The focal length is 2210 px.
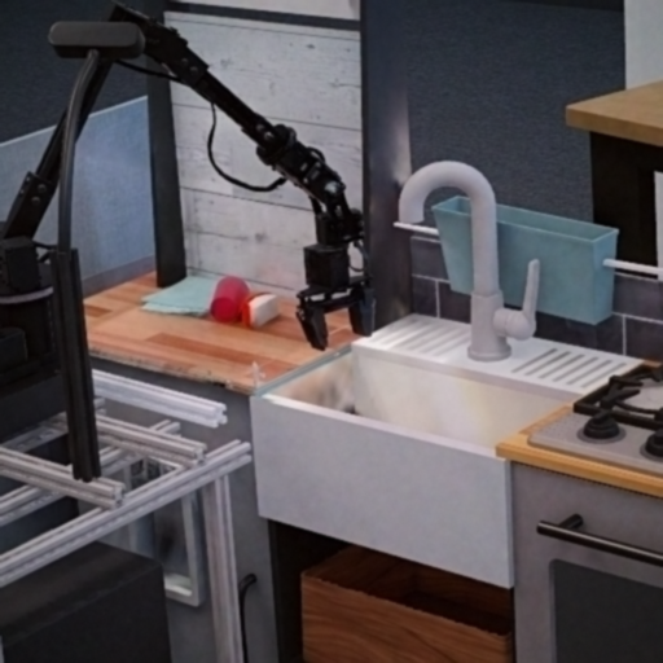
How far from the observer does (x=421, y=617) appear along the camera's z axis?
2.377 meters

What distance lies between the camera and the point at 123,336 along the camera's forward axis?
258.3cm

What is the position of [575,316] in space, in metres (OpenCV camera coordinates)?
(0.264, -0.016, 2.394)

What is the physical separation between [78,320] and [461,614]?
0.772 metres

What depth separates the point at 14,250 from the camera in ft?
7.181

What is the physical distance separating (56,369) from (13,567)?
32.1 cm

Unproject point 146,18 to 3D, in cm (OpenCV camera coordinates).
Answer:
(-18.2, -30.8, 217.7)

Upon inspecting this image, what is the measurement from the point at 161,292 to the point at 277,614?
0.449 metres

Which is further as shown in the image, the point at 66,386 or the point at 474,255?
the point at 474,255

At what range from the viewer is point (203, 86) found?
2.253 m

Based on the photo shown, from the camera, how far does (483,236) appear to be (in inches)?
94.06

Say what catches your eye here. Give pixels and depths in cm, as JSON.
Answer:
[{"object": "knob", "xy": [606, 429], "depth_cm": 216.3}, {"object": "pinkish red cup", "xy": [227, 295], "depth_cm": 259.3}, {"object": "tap spout", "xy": [455, 172], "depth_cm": 236.6}, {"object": "tap lever", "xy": [525, 324], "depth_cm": 239.1}, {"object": "mint green folded cloth", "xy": [181, 293], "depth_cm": 270.2}]

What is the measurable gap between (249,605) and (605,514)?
551mm

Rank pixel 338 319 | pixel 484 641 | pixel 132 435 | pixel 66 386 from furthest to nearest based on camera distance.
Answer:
pixel 338 319
pixel 484 641
pixel 132 435
pixel 66 386

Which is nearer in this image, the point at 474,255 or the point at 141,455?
the point at 141,455

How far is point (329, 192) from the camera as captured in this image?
2.332 meters

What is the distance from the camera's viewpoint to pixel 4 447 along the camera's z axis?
2234mm

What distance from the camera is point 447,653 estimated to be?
2368mm
